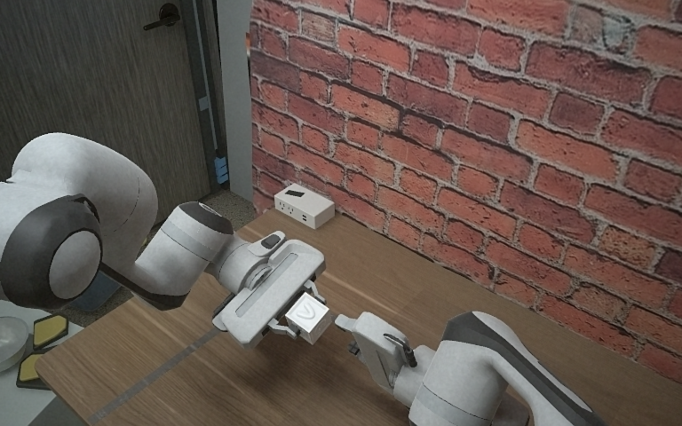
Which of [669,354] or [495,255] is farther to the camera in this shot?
[495,255]

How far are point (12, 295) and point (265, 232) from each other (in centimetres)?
93.2

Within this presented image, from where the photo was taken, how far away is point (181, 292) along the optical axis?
0.95 metres

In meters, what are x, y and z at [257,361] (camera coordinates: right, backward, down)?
(-0.161, -1.151, 0.285)

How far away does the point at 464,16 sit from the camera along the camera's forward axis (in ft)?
3.49

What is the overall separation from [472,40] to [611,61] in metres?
0.24

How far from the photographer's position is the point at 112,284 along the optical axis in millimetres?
2498

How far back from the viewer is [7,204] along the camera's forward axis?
55.3 centimetres

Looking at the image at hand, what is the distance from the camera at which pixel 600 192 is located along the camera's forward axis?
40.67 inches

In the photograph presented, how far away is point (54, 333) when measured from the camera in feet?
6.50

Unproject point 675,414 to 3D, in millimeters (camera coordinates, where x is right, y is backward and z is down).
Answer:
(588, -1055, 353)

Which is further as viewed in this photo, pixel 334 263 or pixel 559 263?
pixel 334 263

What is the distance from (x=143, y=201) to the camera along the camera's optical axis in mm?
728

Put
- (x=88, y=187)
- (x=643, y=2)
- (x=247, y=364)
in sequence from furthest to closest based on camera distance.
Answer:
(x=247, y=364) → (x=643, y=2) → (x=88, y=187)

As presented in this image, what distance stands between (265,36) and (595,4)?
770 millimetres

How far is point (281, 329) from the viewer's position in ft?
3.13

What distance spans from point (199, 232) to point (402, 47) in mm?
548
